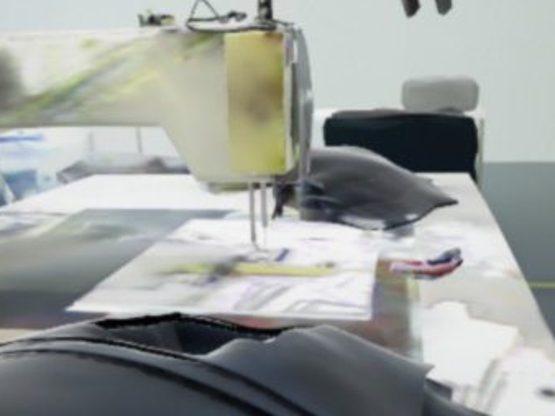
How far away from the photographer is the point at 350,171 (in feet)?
3.94

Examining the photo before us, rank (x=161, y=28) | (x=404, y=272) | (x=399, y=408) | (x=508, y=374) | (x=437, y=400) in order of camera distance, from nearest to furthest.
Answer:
(x=399, y=408) → (x=437, y=400) → (x=508, y=374) → (x=404, y=272) → (x=161, y=28)

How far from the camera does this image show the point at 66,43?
79.2 centimetres

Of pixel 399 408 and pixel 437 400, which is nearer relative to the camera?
pixel 399 408

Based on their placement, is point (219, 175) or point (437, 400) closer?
point (437, 400)

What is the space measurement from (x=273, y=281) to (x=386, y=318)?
6.56 inches

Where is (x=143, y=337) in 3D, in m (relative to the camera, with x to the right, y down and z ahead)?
(-0.093, 0.090, 0.451)

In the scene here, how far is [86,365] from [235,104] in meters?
0.45

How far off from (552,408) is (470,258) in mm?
390

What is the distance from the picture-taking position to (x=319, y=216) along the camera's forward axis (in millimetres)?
1072

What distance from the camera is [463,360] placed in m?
0.57

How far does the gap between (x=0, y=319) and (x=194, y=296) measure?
0.693 ft

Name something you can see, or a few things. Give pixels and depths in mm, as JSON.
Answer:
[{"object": "flat whitish plate", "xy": [163, 277], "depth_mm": 822}]

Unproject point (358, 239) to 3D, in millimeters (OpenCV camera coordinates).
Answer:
(121, 47, 965)

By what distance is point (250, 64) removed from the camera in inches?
27.56

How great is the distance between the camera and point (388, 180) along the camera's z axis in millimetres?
1206

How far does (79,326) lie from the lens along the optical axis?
37.2 cm

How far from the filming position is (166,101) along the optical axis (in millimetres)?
780
